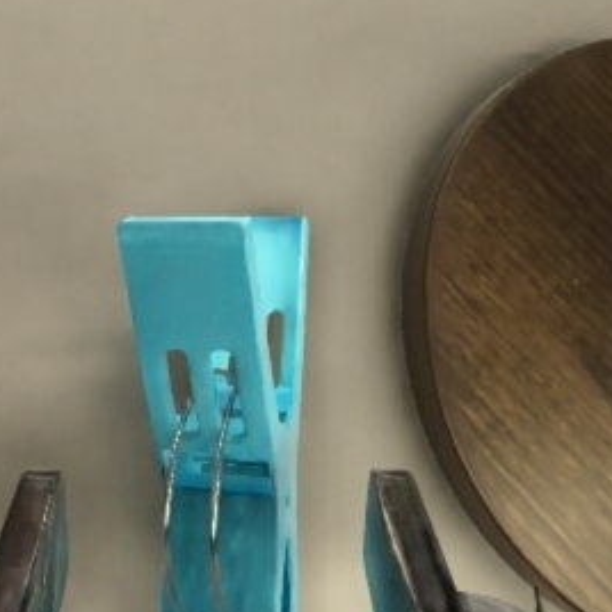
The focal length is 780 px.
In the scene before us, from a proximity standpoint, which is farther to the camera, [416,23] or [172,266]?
[416,23]

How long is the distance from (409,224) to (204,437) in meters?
0.099

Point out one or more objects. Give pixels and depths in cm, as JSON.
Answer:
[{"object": "blue clothespin", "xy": [227, 526], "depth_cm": 15.4}]

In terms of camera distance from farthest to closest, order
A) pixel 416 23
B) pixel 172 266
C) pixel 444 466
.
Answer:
pixel 416 23 → pixel 444 466 → pixel 172 266

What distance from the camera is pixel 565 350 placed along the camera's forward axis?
0.211m

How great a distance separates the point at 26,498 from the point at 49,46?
0.398 ft

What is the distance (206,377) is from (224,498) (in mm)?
29

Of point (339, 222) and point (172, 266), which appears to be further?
point (339, 222)

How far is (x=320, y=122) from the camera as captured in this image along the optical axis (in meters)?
0.214

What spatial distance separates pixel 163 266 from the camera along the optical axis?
0.126 metres

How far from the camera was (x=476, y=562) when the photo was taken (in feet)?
0.698

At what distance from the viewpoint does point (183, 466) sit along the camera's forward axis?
0.542 feet

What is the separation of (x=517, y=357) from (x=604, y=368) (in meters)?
0.024

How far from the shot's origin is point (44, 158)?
7.41 inches

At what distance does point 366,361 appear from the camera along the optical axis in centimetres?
21.0

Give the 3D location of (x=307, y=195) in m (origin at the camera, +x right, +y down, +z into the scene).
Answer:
(0.000, -0.030, 0.210)

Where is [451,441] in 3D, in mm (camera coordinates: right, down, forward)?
(34, 32, 198)

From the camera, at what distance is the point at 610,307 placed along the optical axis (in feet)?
0.711
